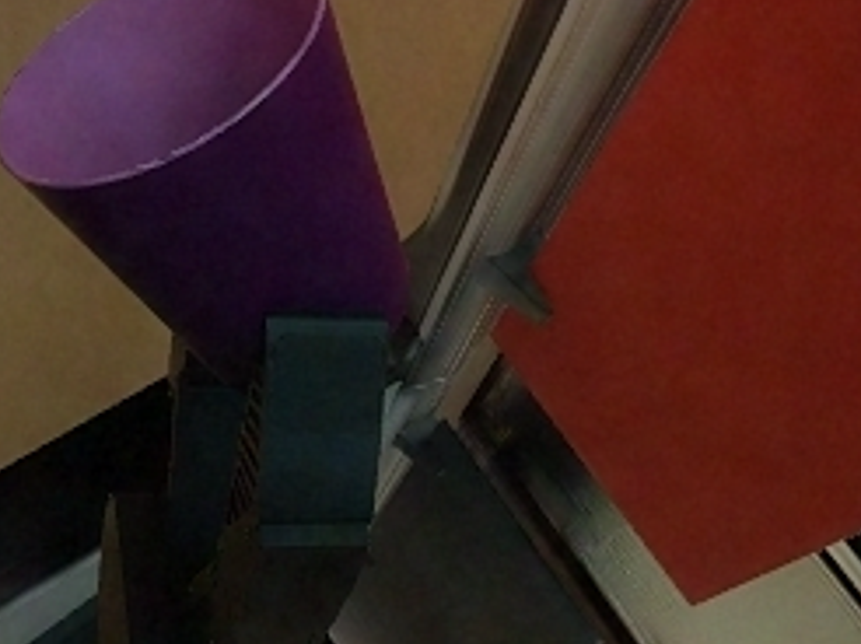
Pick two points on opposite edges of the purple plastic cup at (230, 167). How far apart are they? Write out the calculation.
Physical size ≈ 6.5 cm
Edges: (69, 230), (363, 116)
Size in pixels = √((363 - 69)² + (230 - 116)²) = 315 px
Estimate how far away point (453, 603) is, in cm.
186.5
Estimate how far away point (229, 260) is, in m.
0.254
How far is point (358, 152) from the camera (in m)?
0.265
